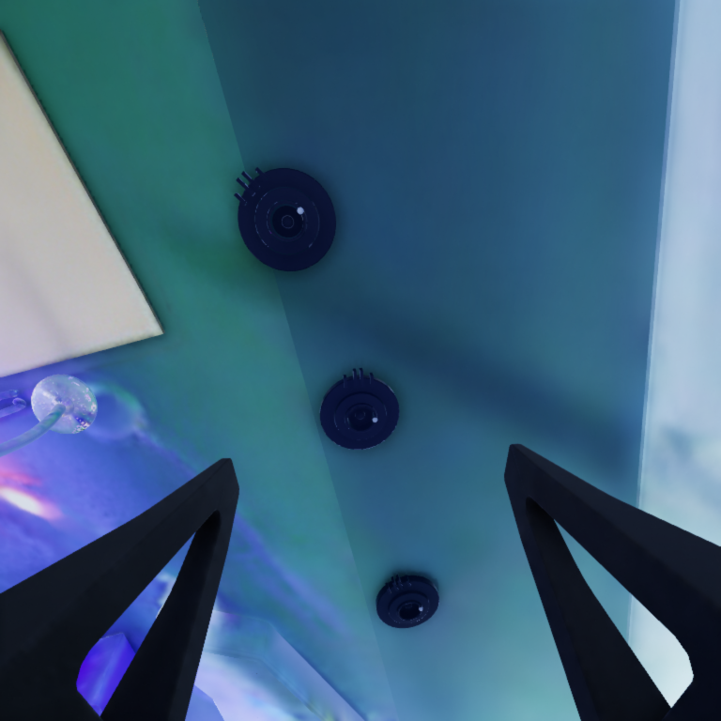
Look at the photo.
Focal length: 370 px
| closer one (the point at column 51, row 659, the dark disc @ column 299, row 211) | The point at column 51, row 659 |
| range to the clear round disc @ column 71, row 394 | 22 cm |
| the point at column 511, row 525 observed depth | 31 cm |
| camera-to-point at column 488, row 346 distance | 25 cm |
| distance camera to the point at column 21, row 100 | 18 cm |
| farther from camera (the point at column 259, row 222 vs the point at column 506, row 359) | The point at column 506, row 359 |
